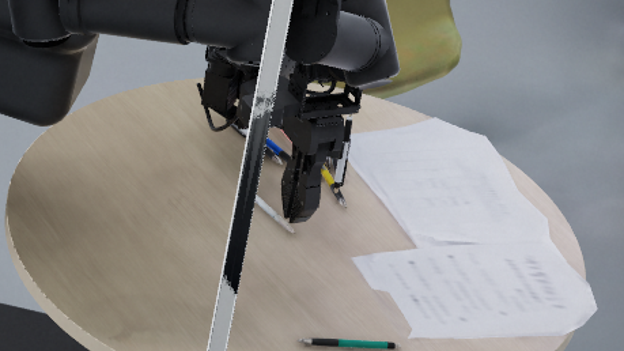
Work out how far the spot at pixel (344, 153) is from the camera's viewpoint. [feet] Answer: Estimated at 14.0 feet.
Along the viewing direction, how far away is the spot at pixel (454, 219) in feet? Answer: It's about 14.4 feet away.
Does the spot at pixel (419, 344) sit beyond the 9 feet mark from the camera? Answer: Yes
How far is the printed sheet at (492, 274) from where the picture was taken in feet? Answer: Depth: 14.1 feet.
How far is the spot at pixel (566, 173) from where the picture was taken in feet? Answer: About 19.8 feet from the camera.
